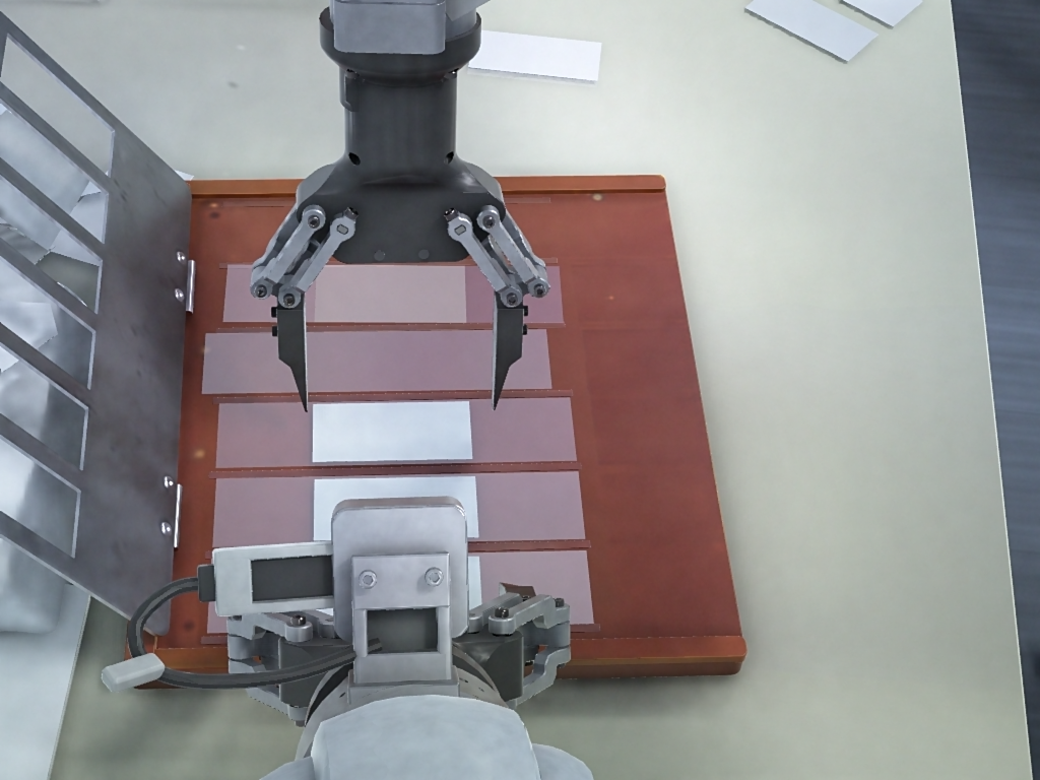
distance the slotted board at pixel (x=138, y=423) and the translucent film at pixel (x=239, y=434)
I need it in centimetres.
=> 5.5
Give me the range from the camera to the translucent film at pixel (x=239, y=434). I need it in centimetres.
=> 86.1
The white strip at pixel (x=330, y=441): how long in centimetres?
=> 7.6
